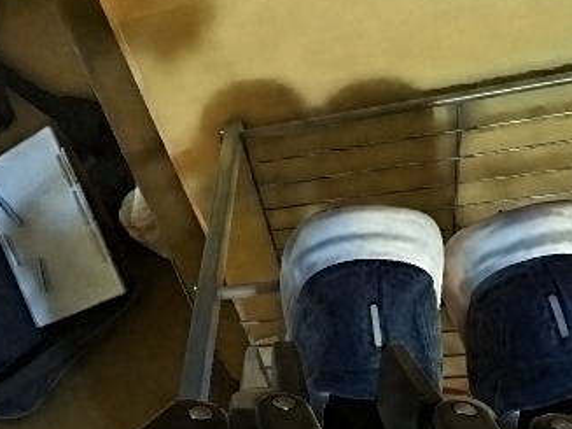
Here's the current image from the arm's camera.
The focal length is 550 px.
**Question:** the depth at the point at (46,247)? Give it in mm.
**Answer:** 910 mm

**Question:** Range to the flat rectangular slab near (55,203)? Give it in mm.
**Answer:** 898 mm

**Question:** whats closer to the camera the point at (567,25) or the metal shoe rack near (207,326)
**Answer:** the metal shoe rack near (207,326)

**Question:** Which of these is closer to the viewer: the point at (411,254) or the point at (560,32)?
**Answer:** the point at (411,254)

**Question:** Tell me how far into the scene the point at (200,46) sits, measured from the camera. Give it in mm.
**Answer:** 507 mm

